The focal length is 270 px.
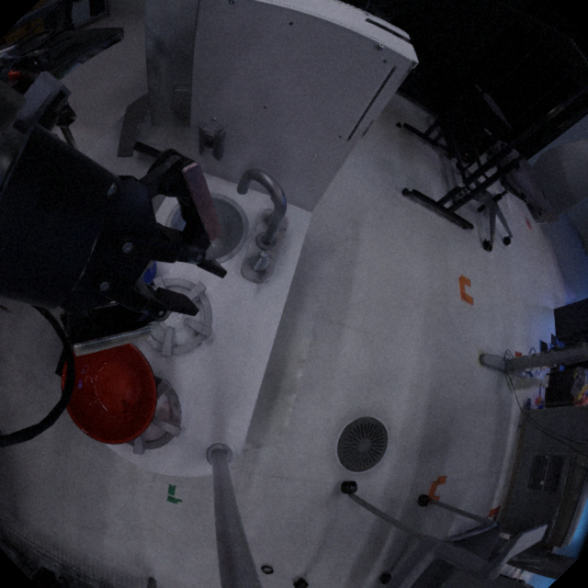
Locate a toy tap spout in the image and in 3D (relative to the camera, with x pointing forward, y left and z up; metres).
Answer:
[280, 196], at (0.369, 0.019, 0.141)

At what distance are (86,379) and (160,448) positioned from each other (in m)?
0.163

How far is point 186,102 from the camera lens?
0.536 meters

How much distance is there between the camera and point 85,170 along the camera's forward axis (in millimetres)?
77

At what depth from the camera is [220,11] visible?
19.6 cm

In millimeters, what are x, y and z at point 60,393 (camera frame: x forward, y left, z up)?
(621, 798, -340)

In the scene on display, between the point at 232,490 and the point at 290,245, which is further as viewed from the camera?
the point at 290,245

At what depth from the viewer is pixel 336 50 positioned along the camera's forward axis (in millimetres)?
236

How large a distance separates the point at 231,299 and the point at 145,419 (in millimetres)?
248

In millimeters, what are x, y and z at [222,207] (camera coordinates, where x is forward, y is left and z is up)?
(532, 150, 183)

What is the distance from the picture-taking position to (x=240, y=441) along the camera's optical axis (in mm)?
395

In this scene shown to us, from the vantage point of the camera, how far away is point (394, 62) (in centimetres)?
22.8

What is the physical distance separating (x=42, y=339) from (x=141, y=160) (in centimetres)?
83.6

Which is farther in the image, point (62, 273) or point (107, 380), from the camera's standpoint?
point (107, 380)

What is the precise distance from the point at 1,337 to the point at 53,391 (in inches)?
13.62

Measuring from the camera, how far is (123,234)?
0.112m

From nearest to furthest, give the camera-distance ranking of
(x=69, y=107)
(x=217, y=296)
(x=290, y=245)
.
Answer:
(x=69, y=107)
(x=217, y=296)
(x=290, y=245)

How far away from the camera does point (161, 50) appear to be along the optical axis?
1.268 feet
